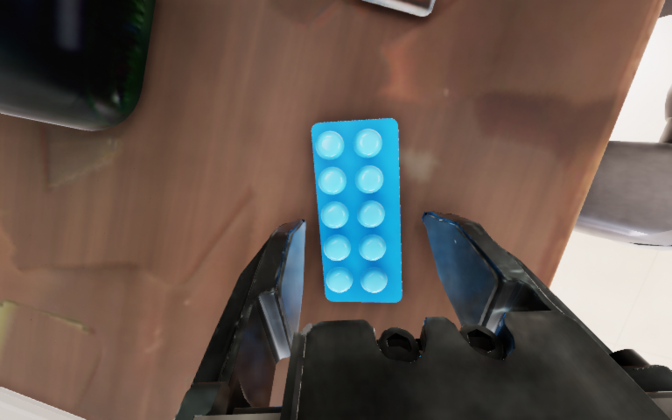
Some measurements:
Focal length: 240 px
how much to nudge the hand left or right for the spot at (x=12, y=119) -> left: 6.7 in
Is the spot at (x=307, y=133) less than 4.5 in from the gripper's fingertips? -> yes
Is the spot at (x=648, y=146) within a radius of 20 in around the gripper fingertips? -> yes
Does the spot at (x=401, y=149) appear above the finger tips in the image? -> yes
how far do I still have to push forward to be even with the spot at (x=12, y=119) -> ~1.1 in
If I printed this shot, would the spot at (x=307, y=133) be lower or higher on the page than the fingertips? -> higher
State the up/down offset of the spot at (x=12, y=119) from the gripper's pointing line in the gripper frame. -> up: 1.5 in
